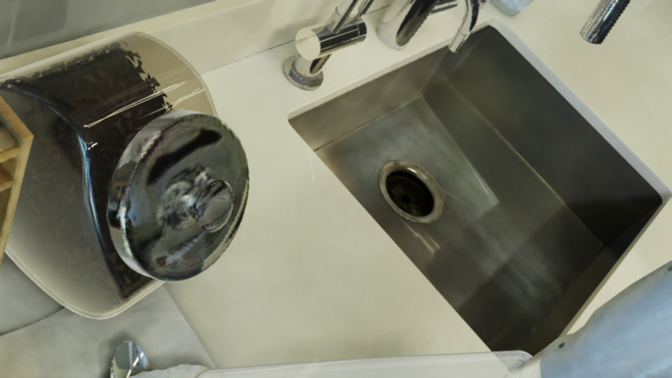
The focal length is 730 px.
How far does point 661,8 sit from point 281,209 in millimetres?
1208

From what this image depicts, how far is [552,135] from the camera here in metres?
1.274

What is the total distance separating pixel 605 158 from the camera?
1.229 meters

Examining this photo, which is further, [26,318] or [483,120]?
[483,120]

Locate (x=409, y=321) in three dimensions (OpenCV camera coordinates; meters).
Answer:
(0.078, 0.140, 0.775)

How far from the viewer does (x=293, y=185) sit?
81.0 cm

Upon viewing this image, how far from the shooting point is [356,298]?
0.760 meters

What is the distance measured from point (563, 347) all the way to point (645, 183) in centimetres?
84.7

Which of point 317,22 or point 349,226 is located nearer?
point 349,226

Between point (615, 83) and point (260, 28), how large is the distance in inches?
28.98

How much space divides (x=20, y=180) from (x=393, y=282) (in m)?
0.425

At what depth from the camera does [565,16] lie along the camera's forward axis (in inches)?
53.73

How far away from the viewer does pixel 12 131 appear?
1.495 ft

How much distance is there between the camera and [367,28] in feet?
3.442

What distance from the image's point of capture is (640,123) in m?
1.259

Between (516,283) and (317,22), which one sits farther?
(516,283)

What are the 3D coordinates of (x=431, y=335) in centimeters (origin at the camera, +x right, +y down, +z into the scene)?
(10.1, 15.6, 77.7)
